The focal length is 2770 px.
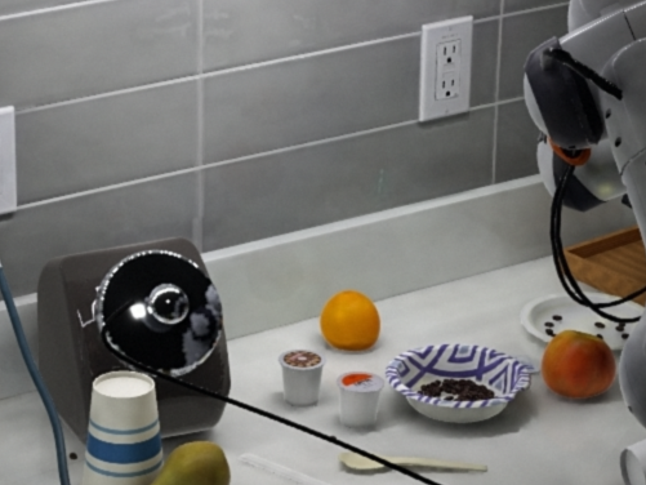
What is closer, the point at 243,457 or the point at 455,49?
the point at 243,457

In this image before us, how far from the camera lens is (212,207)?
2.994 meters

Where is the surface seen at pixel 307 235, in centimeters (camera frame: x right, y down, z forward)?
(-1.7, -0.8, 306.2)

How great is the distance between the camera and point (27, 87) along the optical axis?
110.61 inches

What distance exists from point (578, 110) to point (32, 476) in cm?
68.6

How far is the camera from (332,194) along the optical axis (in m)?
3.083

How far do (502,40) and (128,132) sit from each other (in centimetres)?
49.2

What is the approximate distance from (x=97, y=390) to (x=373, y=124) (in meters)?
0.562

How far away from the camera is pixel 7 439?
281.5 centimetres

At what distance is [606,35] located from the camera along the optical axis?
8.102ft

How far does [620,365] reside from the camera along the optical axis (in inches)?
90.16

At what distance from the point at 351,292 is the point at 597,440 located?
344 millimetres

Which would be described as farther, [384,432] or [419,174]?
[419,174]

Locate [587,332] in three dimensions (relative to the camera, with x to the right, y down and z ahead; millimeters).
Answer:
(294, 100, 3081)

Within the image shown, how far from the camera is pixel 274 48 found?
116.93 inches

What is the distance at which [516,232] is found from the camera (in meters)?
3.237
